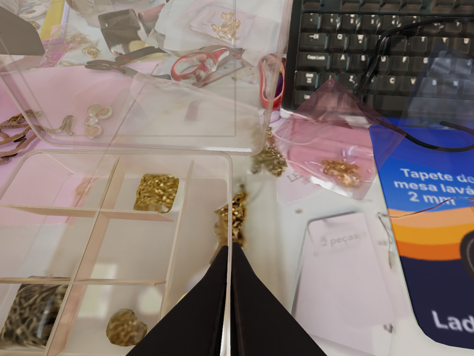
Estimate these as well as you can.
Let me know the depth of the gold beads @ (x=158, y=195). Measure in cm. -> 14.5 cm
hmm, the gold beads @ (x=158, y=195)... left of my hand or right? -> Left
Sideways move to line up with the long chain @ (x=5, y=153), please. Measure in cm. -> 21.8 cm left
